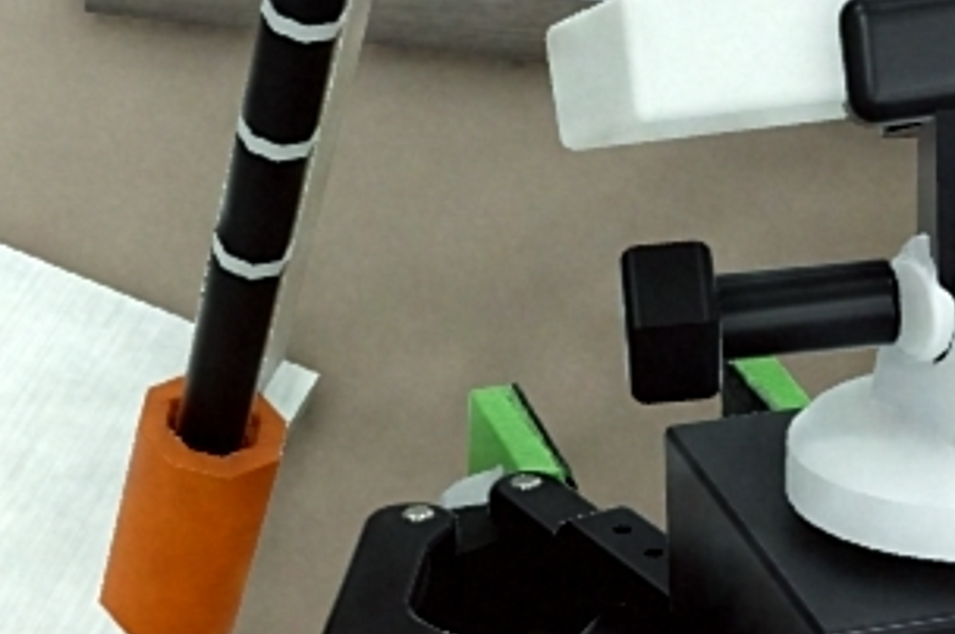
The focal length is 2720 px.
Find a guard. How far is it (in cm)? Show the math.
Pixel: (171, 547)
Endpoints: (123, 498), (260, 533)
Size in the image = √((260 - 123)² + (533 - 498)²) = 141 px
Actual size ≈ 2.6 cm
Depth = focal length · actual size / size in the image = 2720 · 2.6 / 141 = 50.2 cm
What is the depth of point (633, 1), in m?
0.270
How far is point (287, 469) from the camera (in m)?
0.688
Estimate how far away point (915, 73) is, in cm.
27.3
